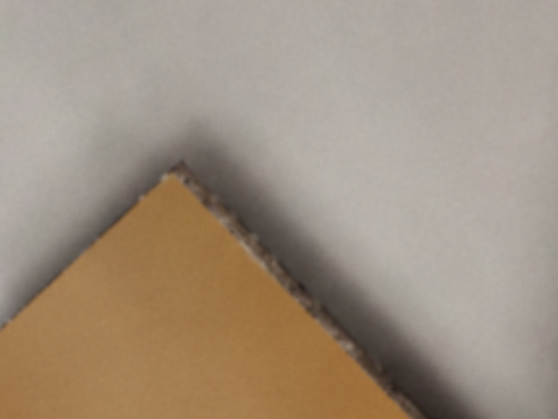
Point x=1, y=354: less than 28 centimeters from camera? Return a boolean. True
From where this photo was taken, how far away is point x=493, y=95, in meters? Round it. 0.13 meters.
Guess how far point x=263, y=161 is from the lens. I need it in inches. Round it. 5 inches.
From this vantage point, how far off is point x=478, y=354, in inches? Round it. 5 inches.
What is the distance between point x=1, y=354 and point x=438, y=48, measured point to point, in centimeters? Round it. 4 centimeters.
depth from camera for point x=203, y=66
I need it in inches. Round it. 5 inches.
